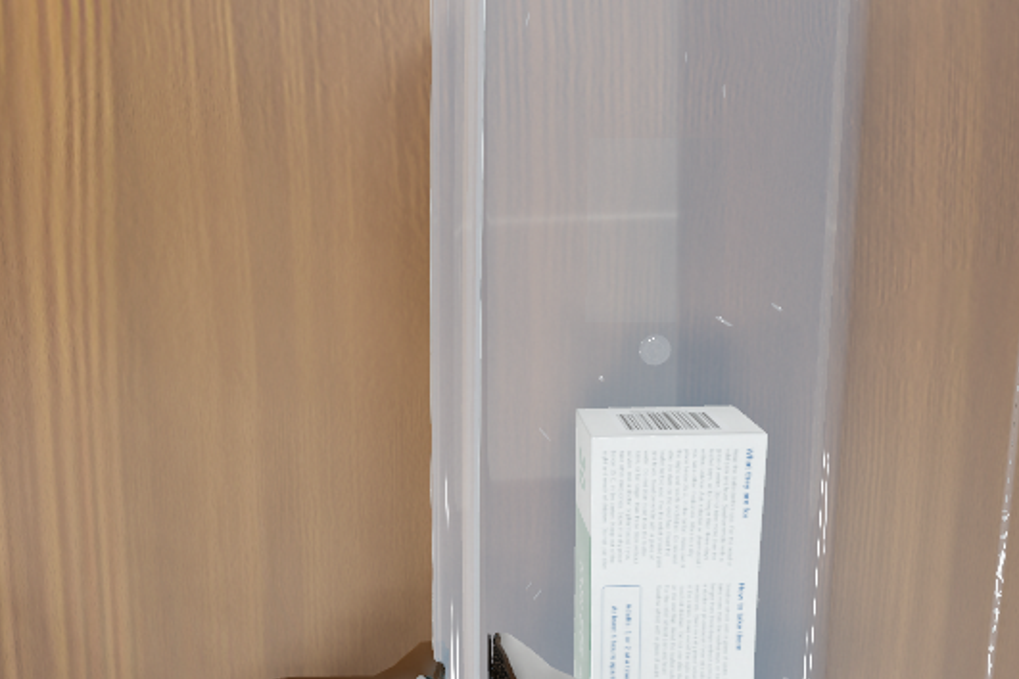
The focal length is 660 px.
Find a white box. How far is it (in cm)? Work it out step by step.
Location: (684, 614)
Edges: (575, 557), (759, 559)
Apparent size = √((759 - 575)² + (559 - 557)²) = 184 px
Physical size ≈ 5.3 cm
Distance = focal length × physical size / apparent size = 660 × 5.3 / 184 = 19.0 cm
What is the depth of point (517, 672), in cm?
10.8
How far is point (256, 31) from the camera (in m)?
0.202
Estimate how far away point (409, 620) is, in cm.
22.6
